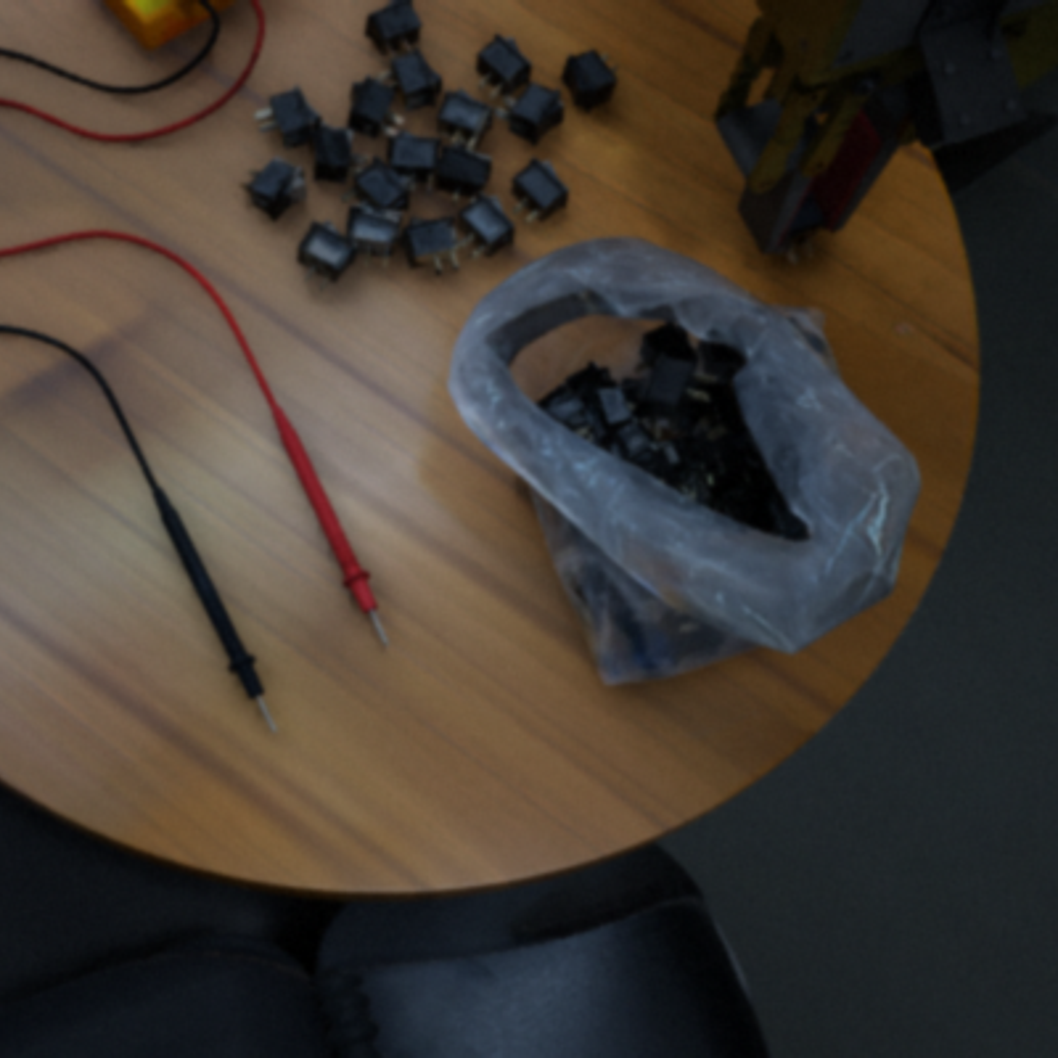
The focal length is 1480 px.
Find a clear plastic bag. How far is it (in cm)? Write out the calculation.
Location: (686, 591)
Opposite edges: (583, 240), (801, 650)
Apparent size = sqrt((801 - 583)**2 + (650 - 240)**2) = 464 px
True size ~ 16.0 cm
Depth = focal length * true size / apparent size = 1480 * 16.0 / 464 = 51.0 cm
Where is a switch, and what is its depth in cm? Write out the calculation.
Location: (411, 80)
Opposite edges: (391, 58), (436, 103)
Apparent size = sqrt((436 - 391)**2 + (103 - 58)**2) = 64 px
True size ~ 2.6 cm
Depth = focal length * true size / apparent size = 1480 * 2.6 / 64 = 60.1 cm
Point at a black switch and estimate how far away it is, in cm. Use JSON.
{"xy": [673, 395], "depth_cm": 53.5}
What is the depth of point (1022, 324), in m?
1.24
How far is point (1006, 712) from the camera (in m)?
1.11
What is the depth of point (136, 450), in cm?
55.2
